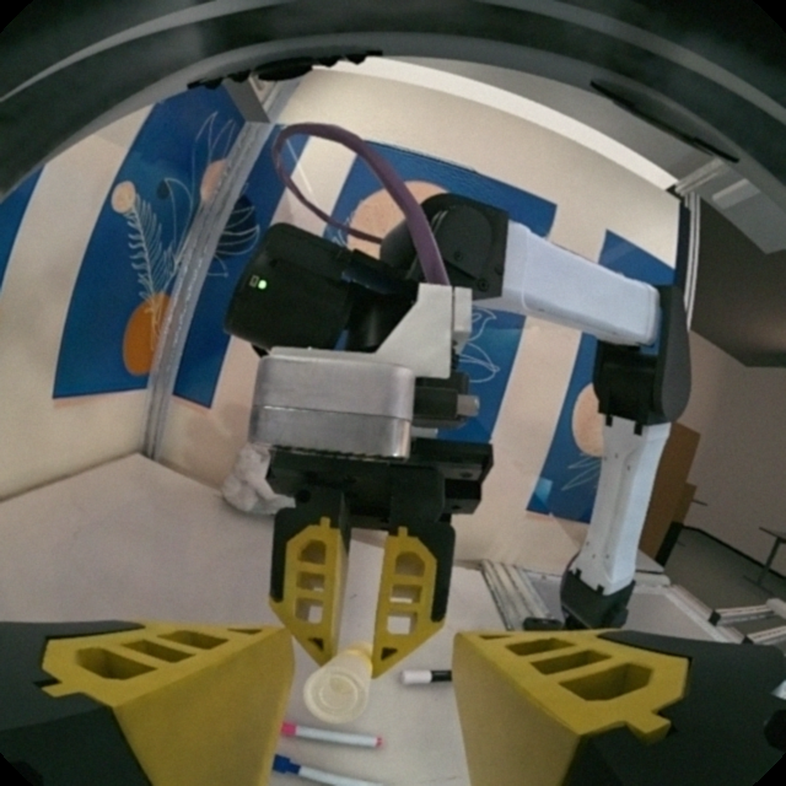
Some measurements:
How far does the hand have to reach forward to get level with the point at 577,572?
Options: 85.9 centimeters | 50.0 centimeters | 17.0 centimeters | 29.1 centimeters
29.1 centimeters

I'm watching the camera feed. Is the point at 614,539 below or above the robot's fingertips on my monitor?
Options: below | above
above

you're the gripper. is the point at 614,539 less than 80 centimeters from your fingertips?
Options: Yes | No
Yes

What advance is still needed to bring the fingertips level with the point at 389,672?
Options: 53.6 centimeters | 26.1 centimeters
26.1 centimeters

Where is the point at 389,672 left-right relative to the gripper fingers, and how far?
0.1 centimeters right.

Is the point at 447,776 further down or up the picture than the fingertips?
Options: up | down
down

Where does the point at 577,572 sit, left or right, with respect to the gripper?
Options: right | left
right

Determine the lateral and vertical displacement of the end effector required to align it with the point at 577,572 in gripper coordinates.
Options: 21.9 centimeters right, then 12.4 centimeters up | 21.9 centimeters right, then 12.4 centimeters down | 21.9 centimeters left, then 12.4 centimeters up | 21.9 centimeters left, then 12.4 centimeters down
21.9 centimeters right, then 12.4 centimeters down

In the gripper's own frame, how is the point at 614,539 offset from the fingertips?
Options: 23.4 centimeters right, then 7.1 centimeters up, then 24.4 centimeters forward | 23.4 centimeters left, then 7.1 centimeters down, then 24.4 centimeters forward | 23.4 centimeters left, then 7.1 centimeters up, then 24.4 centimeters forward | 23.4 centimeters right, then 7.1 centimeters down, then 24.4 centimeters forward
23.4 centimeters right, then 7.1 centimeters down, then 24.4 centimeters forward

